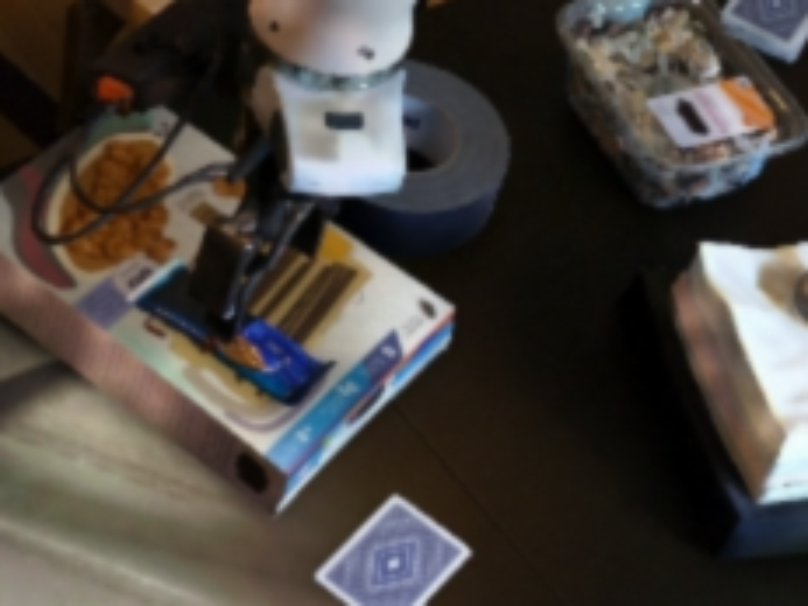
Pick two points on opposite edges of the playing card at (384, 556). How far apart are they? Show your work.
Real span ~ 6.4 cm
Edges: (357, 531), (429, 598)
Span in pixels = sqrt((429 - 357)**2 + (598 - 531)**2) = 98 px
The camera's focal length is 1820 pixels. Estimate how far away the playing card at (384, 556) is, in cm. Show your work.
Depth = focal length * real span / span in pixels = 1820 * 6.4 / 98 = 118.9 cm
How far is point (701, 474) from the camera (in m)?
1.204
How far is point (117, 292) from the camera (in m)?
1.183
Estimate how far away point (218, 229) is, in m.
1.029
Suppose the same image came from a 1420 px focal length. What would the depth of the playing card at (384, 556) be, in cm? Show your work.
Depth = focal length * real span / span in pixels = 1420 * 6.4 / 98 = 92.7 cm
